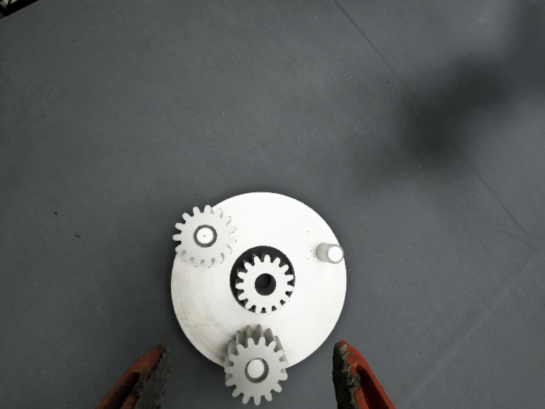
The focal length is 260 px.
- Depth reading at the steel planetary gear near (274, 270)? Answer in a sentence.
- The camera sees the steel planetary gear near (274, 270) at a depth of 18.8 cm.
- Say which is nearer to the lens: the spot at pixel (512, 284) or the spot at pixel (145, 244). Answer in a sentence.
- Between the spot at pixel (512, 284) and the spot at pixel (145, 244), the lens is nearest to the spot at pixel (145, 244).
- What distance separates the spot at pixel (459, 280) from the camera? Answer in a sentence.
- From the viewpoint of this photo, the spot at pixel (459, 280) is 23.5 cm away.
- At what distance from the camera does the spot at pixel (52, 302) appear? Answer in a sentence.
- In this image, the depth of the spot at pixel (52, 302) is roughly 18.8 cm.
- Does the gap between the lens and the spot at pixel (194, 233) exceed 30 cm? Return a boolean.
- false
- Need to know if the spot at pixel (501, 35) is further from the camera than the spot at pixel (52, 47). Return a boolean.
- true
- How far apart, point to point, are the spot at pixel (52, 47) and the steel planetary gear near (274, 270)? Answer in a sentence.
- The direct distance between the spot at pixel (52, 47) and the steel planetary gear near (274, 270) works out to 25.0 cm.
